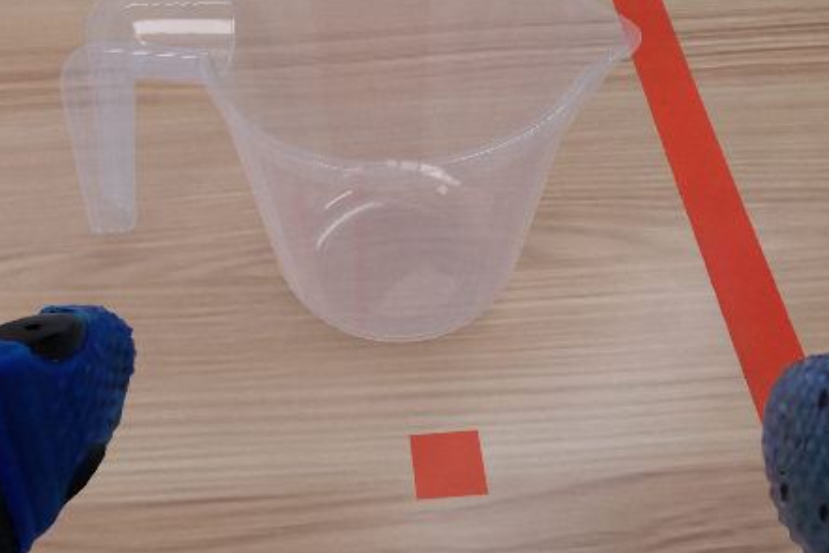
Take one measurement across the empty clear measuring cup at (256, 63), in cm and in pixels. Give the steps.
Physical size ≈ 12.0 cm
Edge pixels: (96, 0), (547, 178)
Size in the image = √((547 - 96)² + (178 - 0)²) = 485 px
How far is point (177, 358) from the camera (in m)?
0.24
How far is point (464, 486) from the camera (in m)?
0.22
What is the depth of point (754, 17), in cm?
32.3
